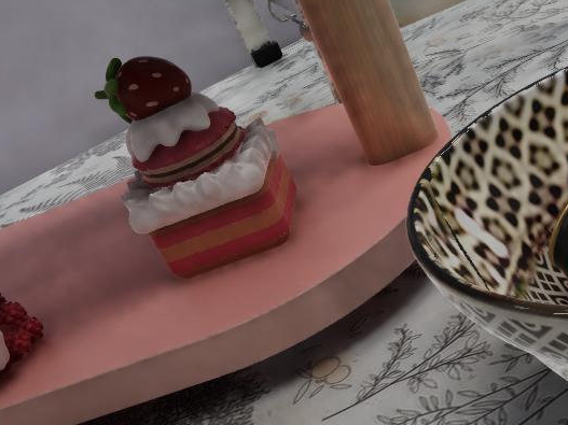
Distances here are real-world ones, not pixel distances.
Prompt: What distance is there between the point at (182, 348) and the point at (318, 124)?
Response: In the real scene, the point at (182, 348) and the point at (318, 124) are separated by 15.6 cm, point to point.

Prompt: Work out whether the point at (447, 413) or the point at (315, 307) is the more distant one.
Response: Seen from the camera, of the point at (447, 413) and the point at (315, 307) the further one is the point at (315, 307).

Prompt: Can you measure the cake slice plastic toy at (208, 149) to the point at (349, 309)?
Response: Between the cake slice plastic toy at (208, 149) and the point at (349, 309), the distance is 7.1 cm.

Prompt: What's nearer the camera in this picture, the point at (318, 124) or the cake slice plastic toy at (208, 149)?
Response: Of the two, the point at (318, 124) and the cake slice plastic toy at (208, 149), the one nearest the camera is the cake slice plastic toy at (208, 149).

